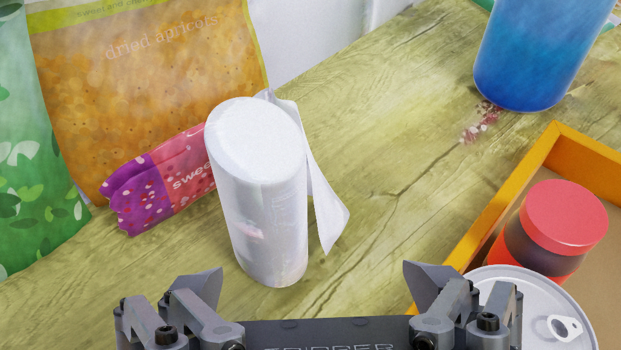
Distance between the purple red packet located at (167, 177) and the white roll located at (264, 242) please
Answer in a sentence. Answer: A string stretched from the purple red packet located at (167, 177) to the white roll located at (264, 242) would measure 11.3 centimetres.
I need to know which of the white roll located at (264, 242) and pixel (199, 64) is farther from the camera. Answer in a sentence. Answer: Looking at the white roll located at (264, 242) and pixel (199, 64), the one further back is pixel (199, 64).
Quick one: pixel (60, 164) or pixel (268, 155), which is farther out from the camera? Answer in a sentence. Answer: Of pixel (268, 155) and pixel (60, 164), the one farther from the camera is pixel (60, 164).
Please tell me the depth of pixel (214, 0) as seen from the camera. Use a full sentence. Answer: The distance from the camera to pixel (214, 0) comes out to 42.4 centimetres.
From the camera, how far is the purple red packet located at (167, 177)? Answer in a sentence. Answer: The z-distance from the camera to the purple red packet located at (167, 177) is 41.9 centimetres.
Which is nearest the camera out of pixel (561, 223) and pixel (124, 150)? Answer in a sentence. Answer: Comparing pixel (561, 223) and pixel (124, 150), the smaller distance from the camera belongs to pixel (561, 223).
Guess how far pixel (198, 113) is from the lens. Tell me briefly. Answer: The depth of pixel (198, 113) is 45.1 centimetres.
